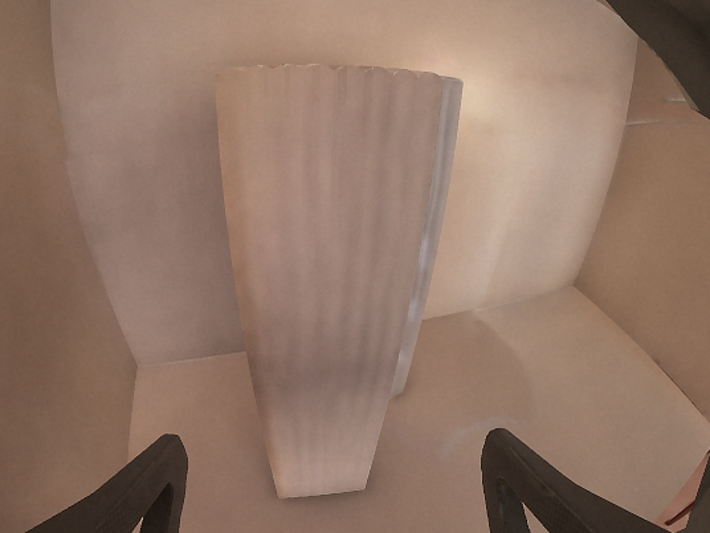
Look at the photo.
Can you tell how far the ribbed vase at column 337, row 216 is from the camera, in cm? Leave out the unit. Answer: 9.1
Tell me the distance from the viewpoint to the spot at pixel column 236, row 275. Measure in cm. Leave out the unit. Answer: 9.5
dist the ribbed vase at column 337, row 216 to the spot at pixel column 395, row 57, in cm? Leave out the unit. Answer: 16.5
